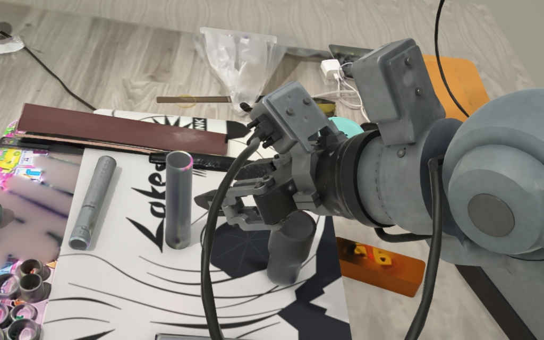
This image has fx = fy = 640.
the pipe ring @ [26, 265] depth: 632 mm
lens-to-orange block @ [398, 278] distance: 1042 mm
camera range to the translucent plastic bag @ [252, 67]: 1385 mm
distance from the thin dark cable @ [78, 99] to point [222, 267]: 756 mm
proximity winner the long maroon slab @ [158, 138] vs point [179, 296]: Point [179, 296]
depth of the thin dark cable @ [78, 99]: 1299 mm
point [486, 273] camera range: 983 mm
